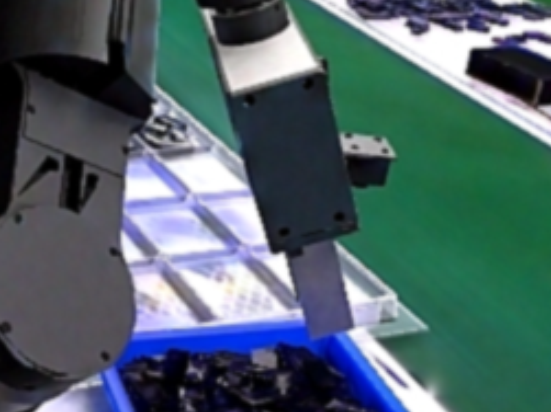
I want to know how far the black rectangular block @ (492, 66) is from the camera.
Answer: Somewhere near 4.7 feet.
Distance between pixel (523, 95) and the black rectangular block @ (492, 66) please
Answer: Around 0.2 feet, point to point.
What distance separates pixel (124, 1) from the camera?
Answer: Roughly 1.4 feet.
Depth estimate for pixel (534, 145), please.
Answer: 4.3 feet.
Looking at this photo, is pixel (523, 95) or pixel (25, 49) farther from where the picture was taken?
Answer: Looks like pixel (523, 95).
What distance separates pixel (431, 134) from the camera?
Answer: 4.2 feet, roughly.
is the camera less than 0.9 feet away from pixel (126, 97)
Answer: No
Between pixel (124, 1) and pixel (470, 176), what's the distance?
Answer: Looks like 2.6 feet.
